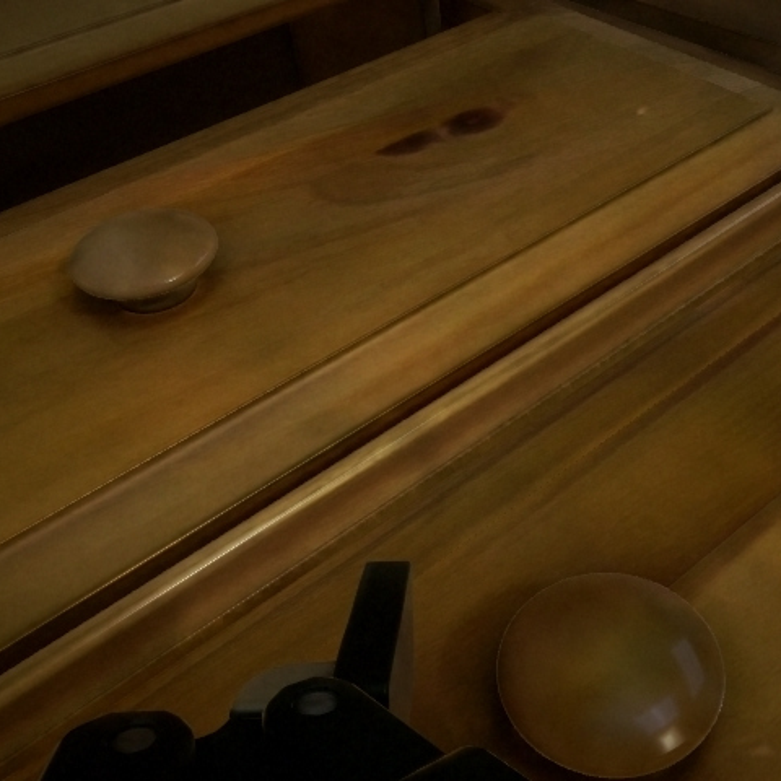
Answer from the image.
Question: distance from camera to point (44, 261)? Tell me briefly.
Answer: Roughly 13.6 in from the viewpoint.

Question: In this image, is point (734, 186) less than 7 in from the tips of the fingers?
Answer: No

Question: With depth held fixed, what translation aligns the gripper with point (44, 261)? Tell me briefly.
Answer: Shift it 7.3 in to the left and 1.2 in up.

